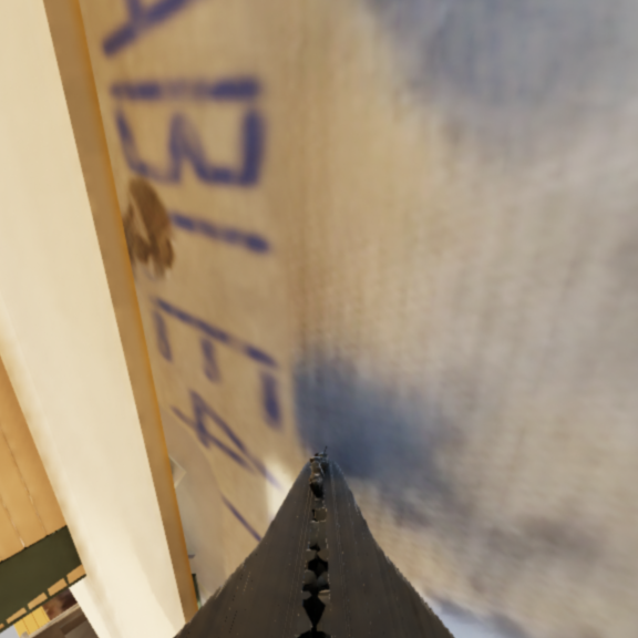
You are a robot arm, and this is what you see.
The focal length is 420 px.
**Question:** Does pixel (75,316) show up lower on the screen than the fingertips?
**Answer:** No.

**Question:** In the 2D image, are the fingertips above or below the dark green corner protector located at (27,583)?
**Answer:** The fingertips appear above the dark green corner protector located at (27,583) in the 2D image.

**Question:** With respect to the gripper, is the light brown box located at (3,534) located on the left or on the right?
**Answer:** Pretty sure it's left.

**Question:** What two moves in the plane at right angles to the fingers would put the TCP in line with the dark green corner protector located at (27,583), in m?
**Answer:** Translate 0.149 meters to the left and 0.128 meters down.

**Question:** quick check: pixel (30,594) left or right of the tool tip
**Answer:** Easy: left.

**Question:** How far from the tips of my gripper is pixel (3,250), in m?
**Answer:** Looks like 0.082 meters.

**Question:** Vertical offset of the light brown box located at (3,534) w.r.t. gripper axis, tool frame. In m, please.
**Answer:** Go 0.092 meters down.

